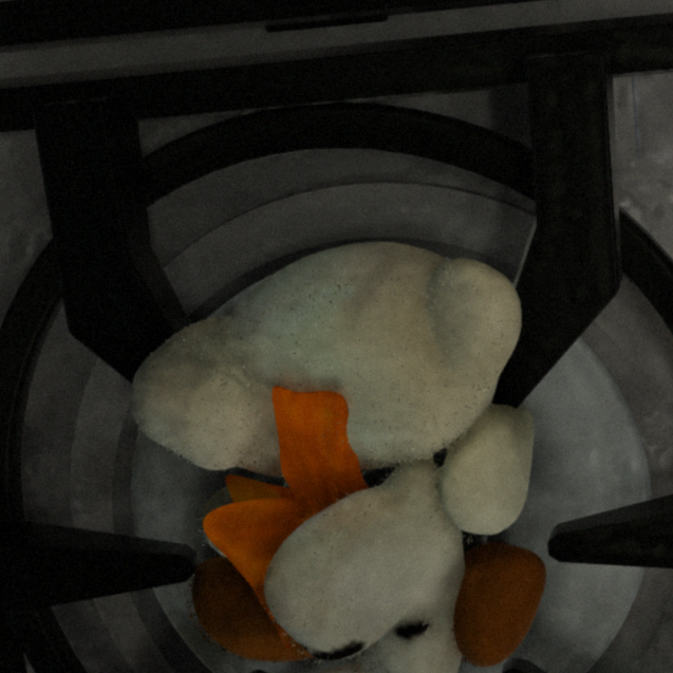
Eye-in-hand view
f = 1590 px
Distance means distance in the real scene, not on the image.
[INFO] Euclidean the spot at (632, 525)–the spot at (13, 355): 9.3 centimeters
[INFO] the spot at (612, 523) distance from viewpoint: 21.6 centimeters
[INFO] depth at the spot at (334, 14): 21.6 centimeters
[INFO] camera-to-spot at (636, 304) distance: 22.7 centimeters
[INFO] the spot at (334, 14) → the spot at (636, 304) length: 5.9 centimeters
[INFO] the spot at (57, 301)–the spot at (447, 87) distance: 6.5 centimeters
